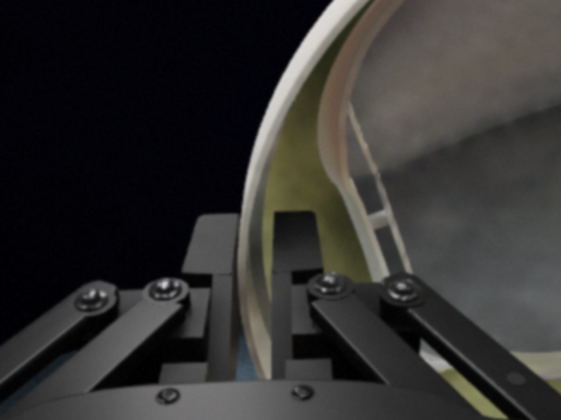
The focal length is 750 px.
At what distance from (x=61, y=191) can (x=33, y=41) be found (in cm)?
28.8

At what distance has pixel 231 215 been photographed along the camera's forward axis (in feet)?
0.436

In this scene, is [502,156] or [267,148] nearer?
[267,148]

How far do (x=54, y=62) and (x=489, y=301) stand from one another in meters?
1.259

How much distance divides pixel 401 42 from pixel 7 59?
4.331 feet

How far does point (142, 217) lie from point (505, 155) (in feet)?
4.270

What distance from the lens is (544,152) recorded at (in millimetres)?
196

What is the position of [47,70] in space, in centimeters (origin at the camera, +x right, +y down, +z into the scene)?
(-41.8, -24.9, 134.0)

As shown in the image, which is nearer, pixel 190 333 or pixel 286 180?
pixel 190 333

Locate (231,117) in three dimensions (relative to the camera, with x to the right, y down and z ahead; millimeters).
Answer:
(-89, -169, 1358)

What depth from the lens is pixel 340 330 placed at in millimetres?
97

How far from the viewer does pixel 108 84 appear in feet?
4.433

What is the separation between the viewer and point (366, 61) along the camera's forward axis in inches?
5.50

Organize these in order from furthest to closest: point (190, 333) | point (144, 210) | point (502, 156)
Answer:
point (144, 210)
point (502, 156)
point (190, 333)

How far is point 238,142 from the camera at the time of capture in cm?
137.4

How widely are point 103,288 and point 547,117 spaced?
13.2cm

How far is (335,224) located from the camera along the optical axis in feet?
0.578

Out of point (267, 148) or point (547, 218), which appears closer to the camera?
point (267, 148)

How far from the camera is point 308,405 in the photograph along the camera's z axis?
82 mm

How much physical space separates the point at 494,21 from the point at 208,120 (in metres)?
1.233

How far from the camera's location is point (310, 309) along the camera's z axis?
0.339ft

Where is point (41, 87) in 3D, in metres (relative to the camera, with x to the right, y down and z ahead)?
(-0.432, -0.221, 1.355)

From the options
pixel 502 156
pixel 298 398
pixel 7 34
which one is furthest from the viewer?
pixel 7 34
